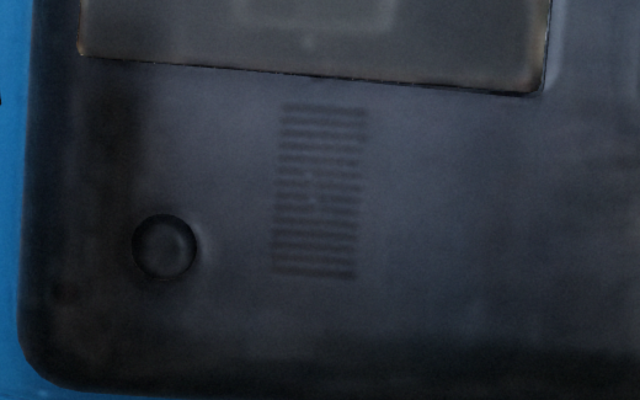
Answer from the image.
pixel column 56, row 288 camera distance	185 mm
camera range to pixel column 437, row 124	177 mm
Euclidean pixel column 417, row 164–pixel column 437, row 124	8 mm
